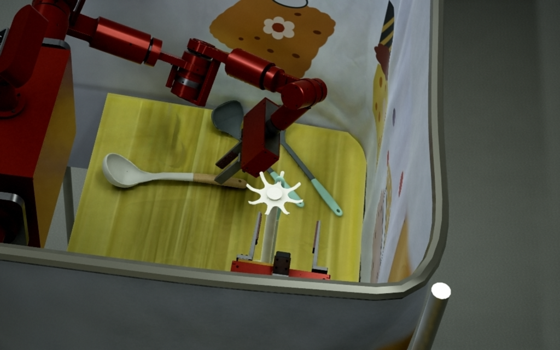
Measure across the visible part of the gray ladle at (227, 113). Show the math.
Real size ~ 7.3 cm
Endpoints: (225, 132), (229, 100)
Size in the image = sqrt((229 - 225)**2 + (132 - 100)**2) = 32 px
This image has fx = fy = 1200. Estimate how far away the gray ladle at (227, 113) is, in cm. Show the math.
Depth = focal length * real size / size in the image = 1200 * 7.3 / 32 = 273.8 cm
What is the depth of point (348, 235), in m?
2.612
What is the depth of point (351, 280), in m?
2.537
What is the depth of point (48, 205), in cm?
216.6
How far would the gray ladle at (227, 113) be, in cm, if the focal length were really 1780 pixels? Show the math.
Depth = focal length * real size / size in the image = 1780 * 7.3 / 32 = 406.1 cm
